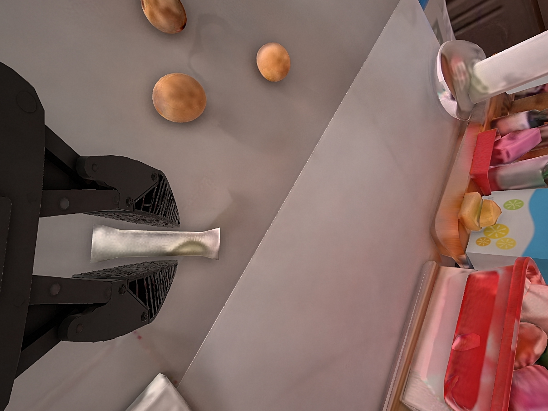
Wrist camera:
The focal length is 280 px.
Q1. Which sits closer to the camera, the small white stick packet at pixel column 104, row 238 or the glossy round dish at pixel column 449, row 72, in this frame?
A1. The small white stick packet, it seems.

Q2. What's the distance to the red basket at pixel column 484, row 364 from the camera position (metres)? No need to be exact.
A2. Approximately 0.29 metres.

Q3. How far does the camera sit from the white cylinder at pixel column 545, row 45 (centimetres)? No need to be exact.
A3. I'd estimate 43 centimetres.

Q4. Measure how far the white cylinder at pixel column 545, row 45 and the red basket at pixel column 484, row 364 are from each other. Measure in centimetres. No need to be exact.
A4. Somewhere around 47 centimetres.

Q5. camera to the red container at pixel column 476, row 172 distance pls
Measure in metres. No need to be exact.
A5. Roughly 0.45 metres.

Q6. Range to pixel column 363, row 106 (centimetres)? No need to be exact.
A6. Roughly 38 centimetres from the viewpoint.

